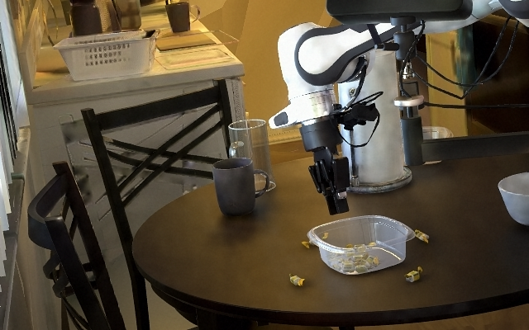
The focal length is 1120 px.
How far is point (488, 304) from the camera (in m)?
1.806
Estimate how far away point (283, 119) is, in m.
2.094
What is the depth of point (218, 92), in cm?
323.0
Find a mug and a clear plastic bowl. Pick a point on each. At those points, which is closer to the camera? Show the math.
Mug: at (233, 200), depth ≈ 236.8 cm
Clear plastic bowl: at (390, 238), depth ≈ 206.8 cm
Comparison: 206.8 < 236.8
Closer to the camera: clear plastic bowl
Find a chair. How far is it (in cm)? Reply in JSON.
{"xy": [61, 250], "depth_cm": 204.9}
